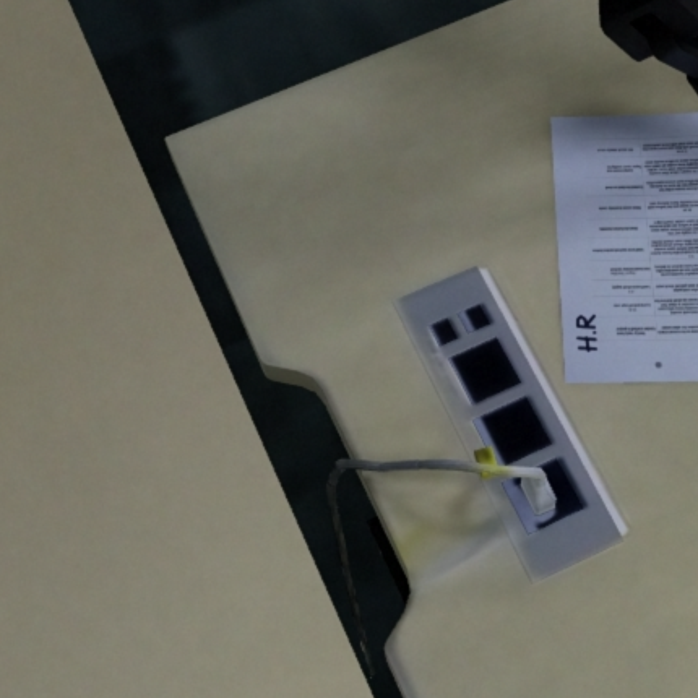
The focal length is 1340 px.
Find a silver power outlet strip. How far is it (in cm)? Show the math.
Position in the image: (518, 406)
Endpoints: (437, 282), (578, 563)
Size in the image = √((578 - 437)² + (563 - 282)²) = 314 px
Real size ≈ 21.1 cm
Distance = focal length × real size / size in the image = 1340 × 21.1 / 314 = 90.0 cm
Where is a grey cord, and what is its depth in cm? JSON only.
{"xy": [341, 551], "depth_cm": 101.8}
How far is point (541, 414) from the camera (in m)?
0.872
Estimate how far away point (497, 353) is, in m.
0.892
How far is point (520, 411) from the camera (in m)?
0.873
